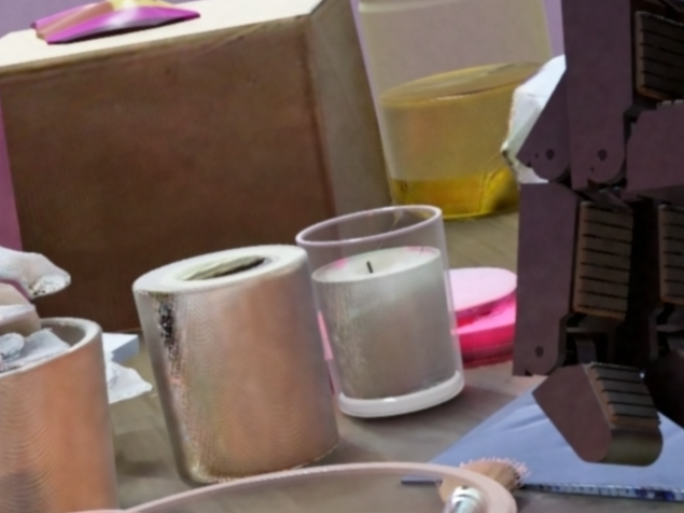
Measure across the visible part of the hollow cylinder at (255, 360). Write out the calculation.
Physical span ~ 5.7 cm
Opposite edges: (155, 379), (324, 348)
Apparent span = sqrt((324 - 155)**2 + (379 - 348)**2) = 172 px
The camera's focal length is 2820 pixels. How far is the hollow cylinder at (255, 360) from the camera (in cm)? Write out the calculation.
Depth = focal length * physical span / apparent span = 2820 * 5.7 / 172 = 93.5 cm
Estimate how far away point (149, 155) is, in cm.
117.8
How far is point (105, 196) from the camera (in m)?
1.185
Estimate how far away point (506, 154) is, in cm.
123.7
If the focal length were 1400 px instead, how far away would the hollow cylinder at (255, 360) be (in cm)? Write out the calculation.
Depth = focal length * physical span / apparent span = 1400 * 5.7 / 172 = 46.4 cm
